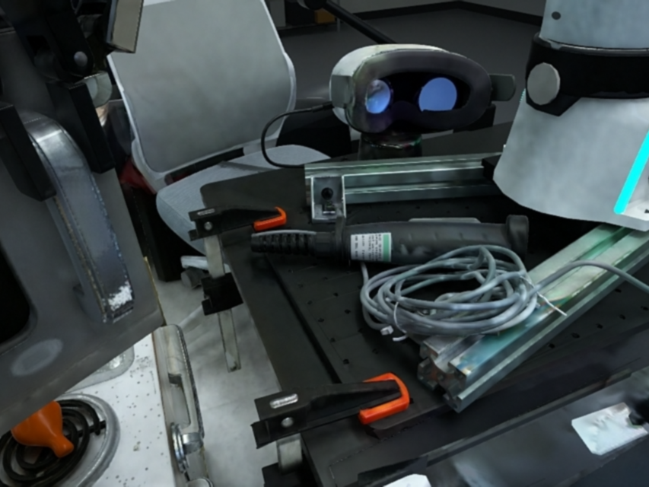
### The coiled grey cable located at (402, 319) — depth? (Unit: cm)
The estimated depth of the coiled grey cable located at (402, 319) from the camera is 33.3 centimeters.

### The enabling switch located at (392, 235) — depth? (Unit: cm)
The estimated depth of the enabling switch located at (392, 235) from the camera is 43.7 centimeters.

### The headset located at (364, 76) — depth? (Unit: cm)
The estimated depth of the headset located at (364, 76) from the camera is 51.1 centimeters.

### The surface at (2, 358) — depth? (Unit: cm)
The estimated depth of the surface at (2, 358) from the camera is 21.5 centimeters.

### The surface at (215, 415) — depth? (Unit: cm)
The estimated depth of the surface at (215, 415) from the camera is 115.1 centimeters.

